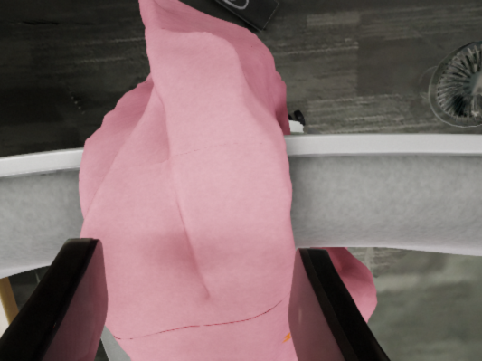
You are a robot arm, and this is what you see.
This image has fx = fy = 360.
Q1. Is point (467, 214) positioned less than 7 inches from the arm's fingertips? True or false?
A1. true

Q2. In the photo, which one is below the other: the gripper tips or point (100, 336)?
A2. In the photo, point (100, 336) is below the gripper tips.

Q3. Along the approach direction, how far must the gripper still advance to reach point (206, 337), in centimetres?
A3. The axial distance from the jaws to point (206, 337) is 1.5 centimetres.

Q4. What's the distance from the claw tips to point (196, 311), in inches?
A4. The distance from the fingertips to point (196, 311) is 1.1 inches.

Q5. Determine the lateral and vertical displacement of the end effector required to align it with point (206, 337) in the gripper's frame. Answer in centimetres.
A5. The in-plane displacement from the gripper axis to point (206, 337) amounts to 0.1 centimetres to the right and 3.4 centimetres down.

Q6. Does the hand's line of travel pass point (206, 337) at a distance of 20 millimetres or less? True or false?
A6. false

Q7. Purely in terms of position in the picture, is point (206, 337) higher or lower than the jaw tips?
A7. In the picture, point (206, 337) appears lower than the jaw tips.

